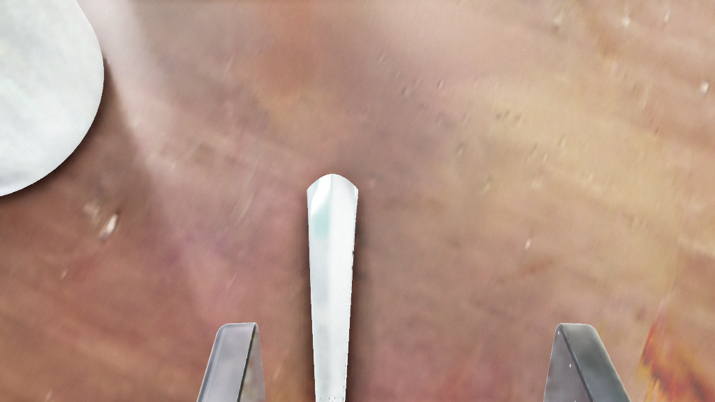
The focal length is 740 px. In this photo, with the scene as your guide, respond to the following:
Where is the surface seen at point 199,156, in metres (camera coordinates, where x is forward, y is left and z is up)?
(0.204, 0.043, 0.012)

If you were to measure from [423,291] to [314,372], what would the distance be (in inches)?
1.39

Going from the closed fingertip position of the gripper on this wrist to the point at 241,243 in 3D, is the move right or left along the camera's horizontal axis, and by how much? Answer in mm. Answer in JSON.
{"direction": "left", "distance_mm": 39}

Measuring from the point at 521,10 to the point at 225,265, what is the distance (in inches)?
4.37

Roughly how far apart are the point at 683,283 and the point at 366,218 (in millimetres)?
85

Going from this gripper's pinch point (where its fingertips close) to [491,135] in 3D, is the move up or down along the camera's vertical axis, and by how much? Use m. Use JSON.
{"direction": "up", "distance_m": 0.046}

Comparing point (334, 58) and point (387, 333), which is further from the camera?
point (334, 58)

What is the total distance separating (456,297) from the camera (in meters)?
0.19

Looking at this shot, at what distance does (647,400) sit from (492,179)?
68 mm

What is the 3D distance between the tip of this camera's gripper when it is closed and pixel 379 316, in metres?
0.05

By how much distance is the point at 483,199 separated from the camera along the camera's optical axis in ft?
0.66

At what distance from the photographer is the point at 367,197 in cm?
20.0

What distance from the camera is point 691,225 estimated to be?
0.649 feet

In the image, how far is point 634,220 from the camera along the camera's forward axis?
19.8 cm

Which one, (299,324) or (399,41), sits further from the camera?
(399,41)

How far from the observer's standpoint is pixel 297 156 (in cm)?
20.4

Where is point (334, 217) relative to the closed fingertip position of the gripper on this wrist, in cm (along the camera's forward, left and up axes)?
(5.2, 1.5, 2.4)

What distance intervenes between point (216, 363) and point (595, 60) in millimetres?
144

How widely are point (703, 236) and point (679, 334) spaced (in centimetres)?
2.7

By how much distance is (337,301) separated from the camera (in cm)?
18.5

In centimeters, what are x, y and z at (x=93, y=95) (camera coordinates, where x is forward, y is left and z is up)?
(20.0, 7.1, 2.9)

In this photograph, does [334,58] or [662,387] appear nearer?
[662,387]

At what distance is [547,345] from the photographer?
190 mm

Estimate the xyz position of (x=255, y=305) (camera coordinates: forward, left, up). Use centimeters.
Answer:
(19.3, 2.6, -2.7)

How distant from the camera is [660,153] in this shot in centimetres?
20.3
